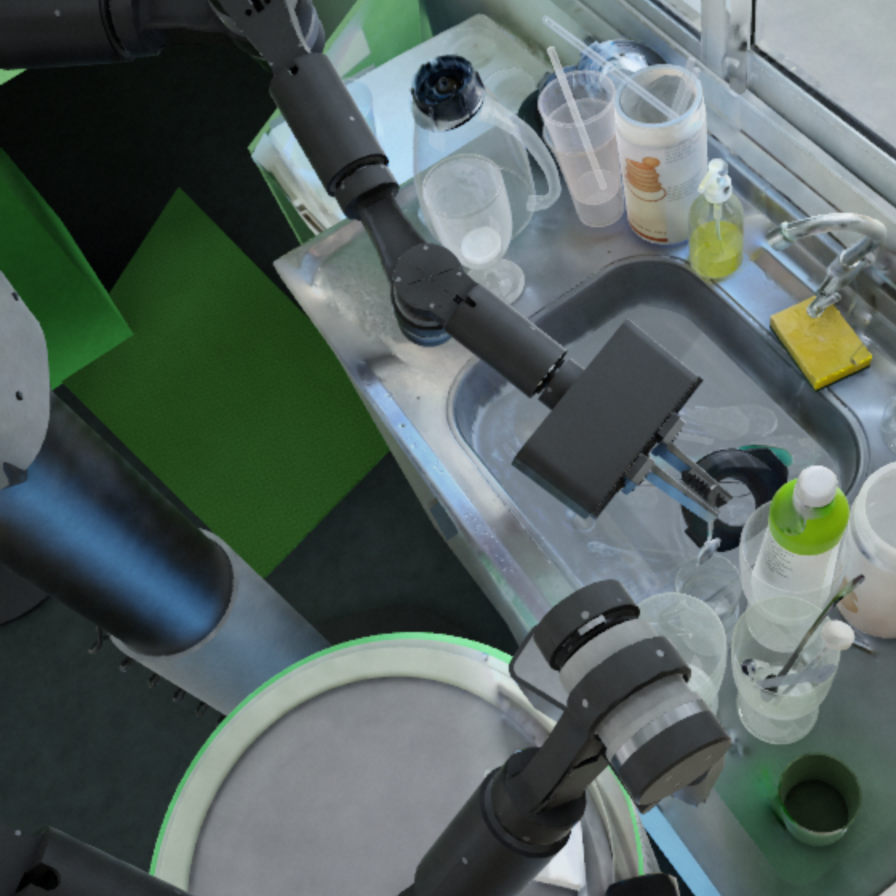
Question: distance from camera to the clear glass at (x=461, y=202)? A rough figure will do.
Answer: 1.3 m

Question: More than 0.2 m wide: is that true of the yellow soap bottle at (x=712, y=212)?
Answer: No

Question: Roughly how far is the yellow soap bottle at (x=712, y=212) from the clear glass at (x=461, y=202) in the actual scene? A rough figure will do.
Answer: 0.3 m

